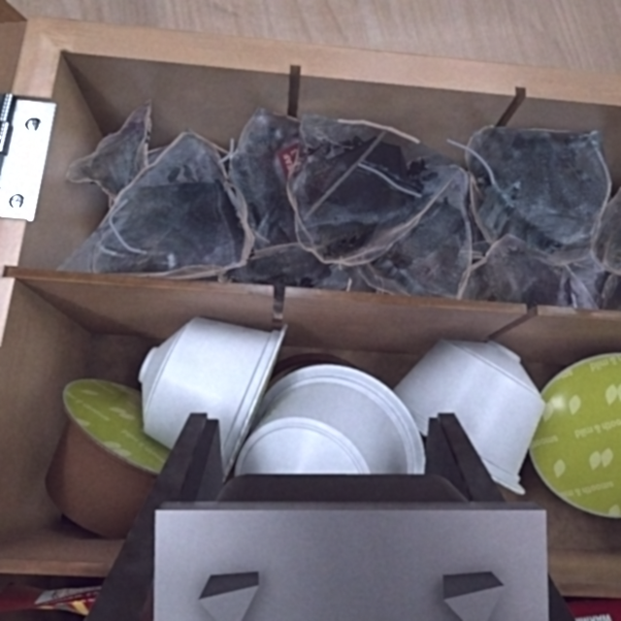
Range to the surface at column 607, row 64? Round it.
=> Around 27 cm
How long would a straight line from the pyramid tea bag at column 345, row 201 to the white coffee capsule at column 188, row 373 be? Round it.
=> Around 7 cm
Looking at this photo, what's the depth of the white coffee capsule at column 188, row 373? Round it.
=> Around 15 cm
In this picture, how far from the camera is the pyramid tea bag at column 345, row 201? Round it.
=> Around 16 cm
